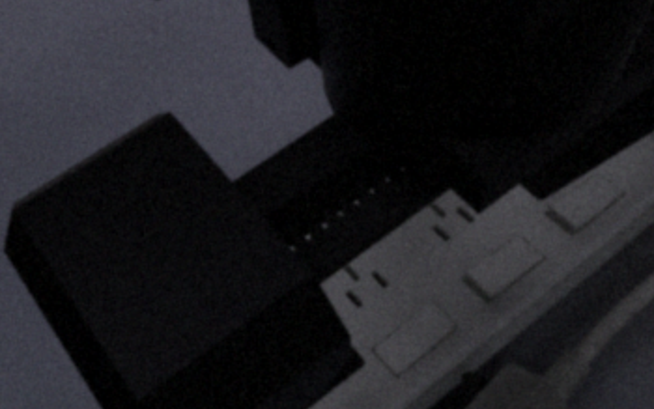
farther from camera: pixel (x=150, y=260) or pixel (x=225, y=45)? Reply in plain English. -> Given pixel (x=150, y=260) and pixel (x=225, y=45), the farther one from the lens is pixel (x=225, y=45).
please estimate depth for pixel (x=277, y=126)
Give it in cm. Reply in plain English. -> Pixel (x=277, y=126) is at a depth of 35.0 cm.
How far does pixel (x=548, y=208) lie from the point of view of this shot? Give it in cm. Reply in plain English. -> The estimated depth of pixel (x=548, y=208) from the camera is 28.2 cm.
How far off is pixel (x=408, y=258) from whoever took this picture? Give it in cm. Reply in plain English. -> Along the camera's viewing axis, pixel (x=408, y=258) is 27.4 cm out.
